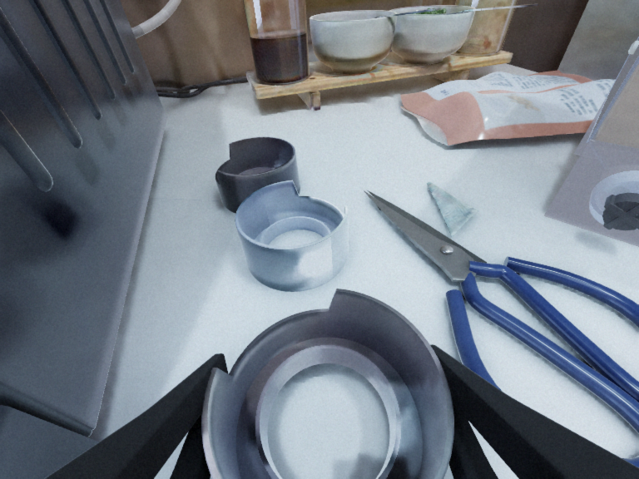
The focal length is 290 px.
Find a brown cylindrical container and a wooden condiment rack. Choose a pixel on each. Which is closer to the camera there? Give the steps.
Brown cylindrical container: pixel (284, 39), depth ~ 34.7 cm
Wooden condiment rack: pixel (405, 70), depth ~ 42.0 cm
Compare the depths: 34.7 < 42.0
Answer: brown cylindrical container
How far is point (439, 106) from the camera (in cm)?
33.9
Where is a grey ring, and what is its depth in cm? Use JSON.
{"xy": [384, 332], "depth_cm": 11.4}
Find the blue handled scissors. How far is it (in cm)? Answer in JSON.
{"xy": [616, 378], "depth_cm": 12.8}
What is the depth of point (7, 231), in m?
0.096
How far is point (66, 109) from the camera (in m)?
0.150
